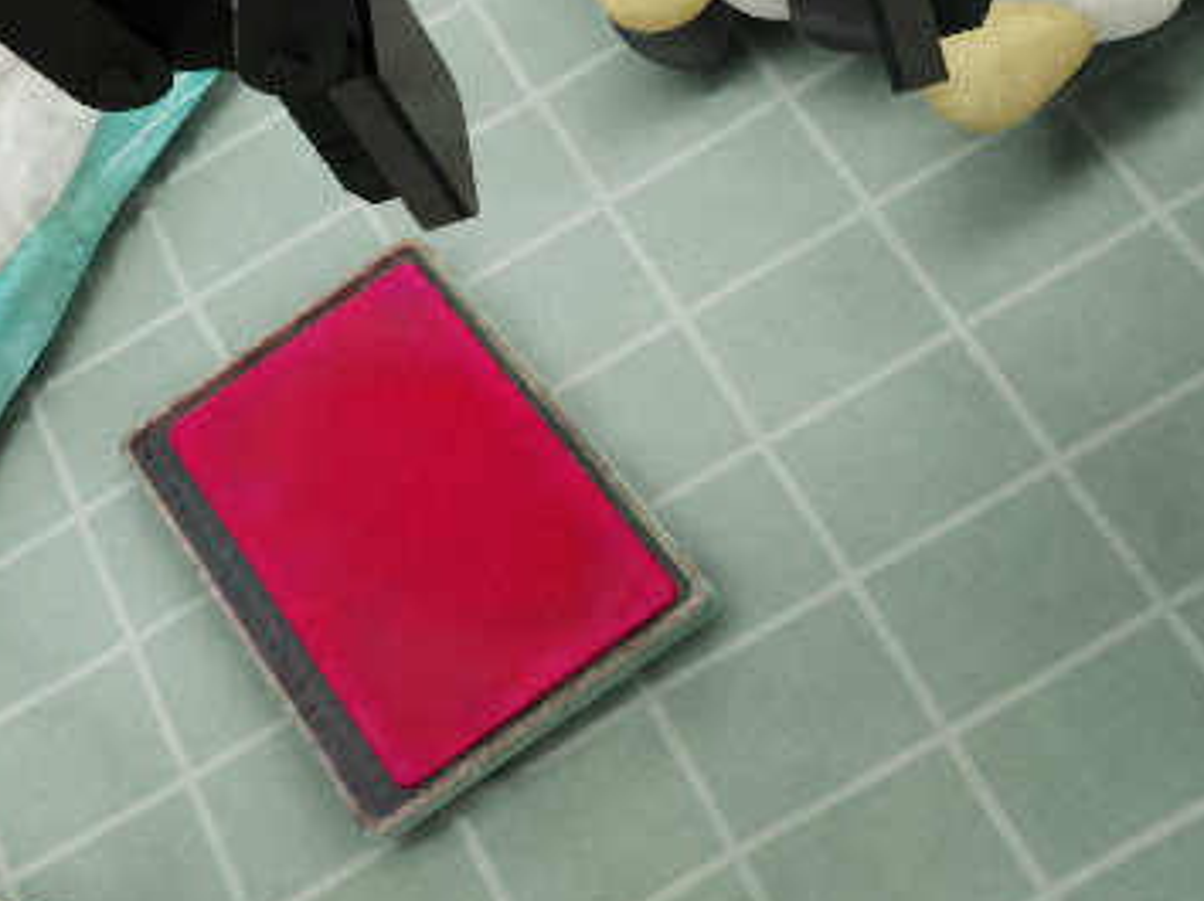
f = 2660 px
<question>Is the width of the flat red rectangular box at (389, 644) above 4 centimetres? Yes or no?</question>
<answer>yes</answer>
